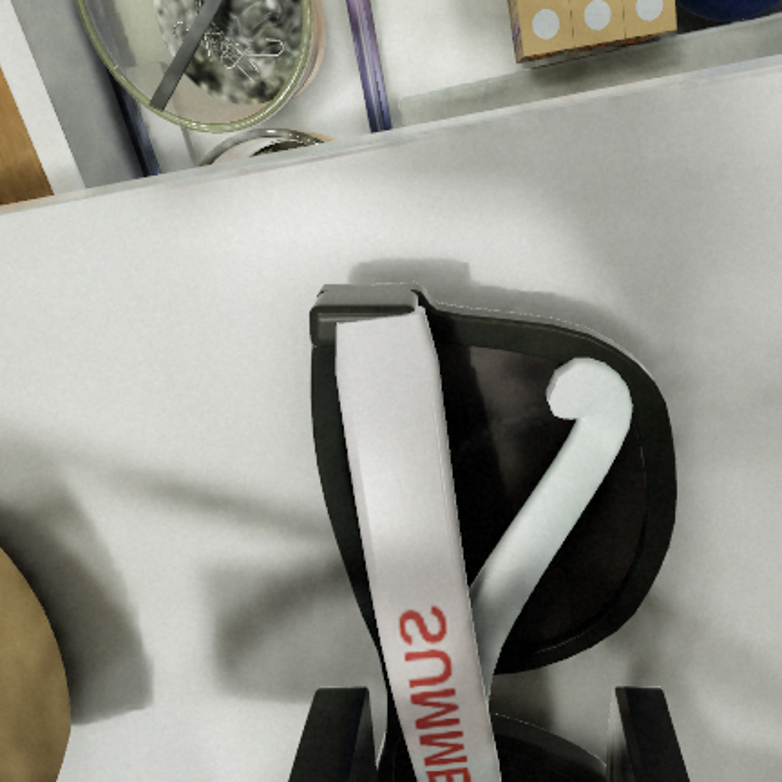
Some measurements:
Input: how much sideways and how much vertical for the gripper to target the dark grey flat strip
Use inches.
Output: left by 4.7, then up by 3.0
Input: Should the end effector go left or right so it's aligned with the glass jar seen at [118, 44]?
Output: left
Input: to get to the point at [125, 366], which way does the gripper go and how far on each axis
Use inches.
Output: left by 2.0, then up by 1.9, then forward by 0.7
Input: Does the hand's line of travel pass the folded black sunglasses at a distance of 2 inches or less?
Output: yes
Input: distance camera the purple rod seen at [370, 75]
Use inches. Number only.
Output: 11.8
Input: How far ahead of the fingertips is the point at [723, 632], measured along the gripper's pointing direction in inches? Number only.
Output: 0.7
Input: Advance the TCP 4.9 inches along its approach direction: would it remain short of the dark grey flat strip?
Output: yes
Input: Which direction, up or down in its own view, must the hand go to point right at the glass jar seen at [118, 44]?
Output: up
